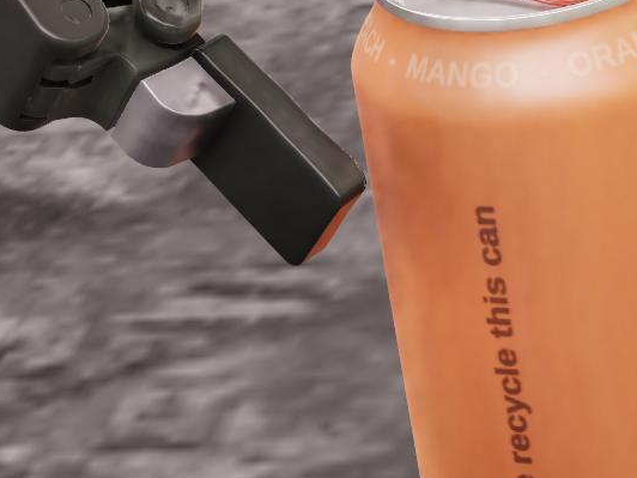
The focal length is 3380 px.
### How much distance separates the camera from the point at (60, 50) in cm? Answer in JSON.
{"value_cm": 55.8}

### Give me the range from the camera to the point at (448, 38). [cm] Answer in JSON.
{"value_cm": 57.2}

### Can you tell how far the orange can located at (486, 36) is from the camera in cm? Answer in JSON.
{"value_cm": 56.9}

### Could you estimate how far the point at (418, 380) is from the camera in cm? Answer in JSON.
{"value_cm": 61.0}

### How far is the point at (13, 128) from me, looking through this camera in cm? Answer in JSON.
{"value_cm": 57.6}

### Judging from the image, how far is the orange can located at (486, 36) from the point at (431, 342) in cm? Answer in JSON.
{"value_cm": 6.1}

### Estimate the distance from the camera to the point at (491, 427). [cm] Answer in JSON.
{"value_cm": 59.9}

